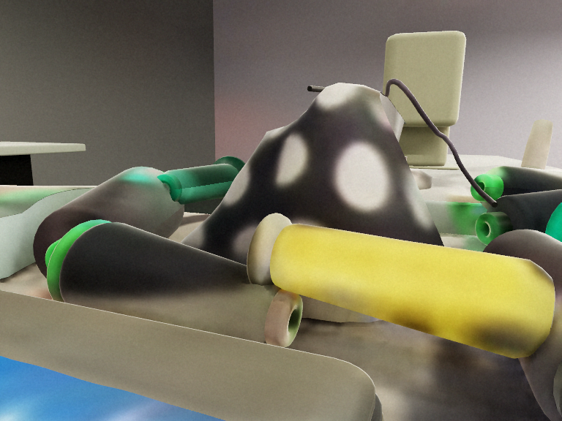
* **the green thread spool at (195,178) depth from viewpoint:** 329 millimetres
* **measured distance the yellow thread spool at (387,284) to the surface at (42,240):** 196 millimetres
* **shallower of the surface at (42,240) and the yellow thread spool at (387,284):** The yellow thread spool at (387,284)
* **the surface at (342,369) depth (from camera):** 118 millimetres
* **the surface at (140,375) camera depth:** 114 millimetres
